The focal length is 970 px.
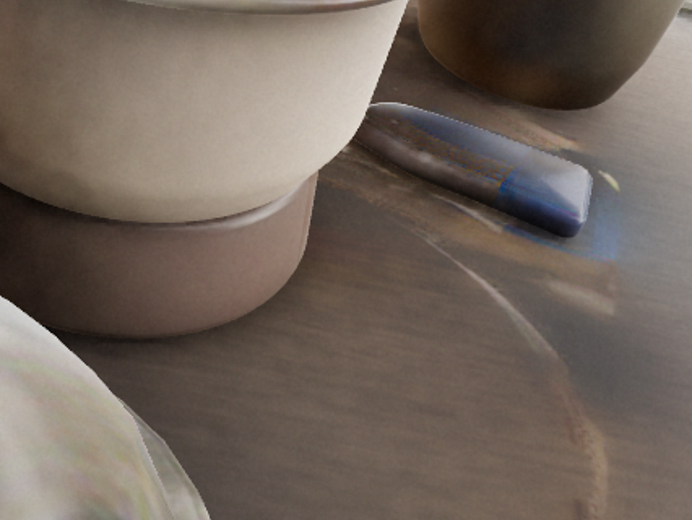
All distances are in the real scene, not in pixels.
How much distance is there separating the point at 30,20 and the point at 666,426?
18.9 centimetres

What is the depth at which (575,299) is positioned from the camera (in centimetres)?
29.3

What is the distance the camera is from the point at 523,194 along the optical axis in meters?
0.31

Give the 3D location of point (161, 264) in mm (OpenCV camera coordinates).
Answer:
(-43, 1, 224)

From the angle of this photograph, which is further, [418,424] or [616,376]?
[616,376]

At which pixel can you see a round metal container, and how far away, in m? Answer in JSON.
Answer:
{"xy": [103, 5], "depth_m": 0.169}

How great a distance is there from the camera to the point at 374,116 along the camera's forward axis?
12.79 inches

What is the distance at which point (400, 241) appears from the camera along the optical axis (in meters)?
0.29

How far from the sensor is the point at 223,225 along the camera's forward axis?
22.6cm

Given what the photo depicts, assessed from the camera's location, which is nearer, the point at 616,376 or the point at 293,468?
the point at 293,468

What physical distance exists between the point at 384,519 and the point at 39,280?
3.76 inches

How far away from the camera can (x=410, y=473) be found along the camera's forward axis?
8.97 inches

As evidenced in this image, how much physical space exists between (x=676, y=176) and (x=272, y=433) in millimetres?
211

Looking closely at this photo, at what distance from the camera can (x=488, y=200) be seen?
1.032ft

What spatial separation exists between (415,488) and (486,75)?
0.634ft

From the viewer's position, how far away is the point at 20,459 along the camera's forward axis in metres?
0.10

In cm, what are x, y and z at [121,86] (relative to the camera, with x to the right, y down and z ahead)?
(-4.3, -3.3, 18.1)
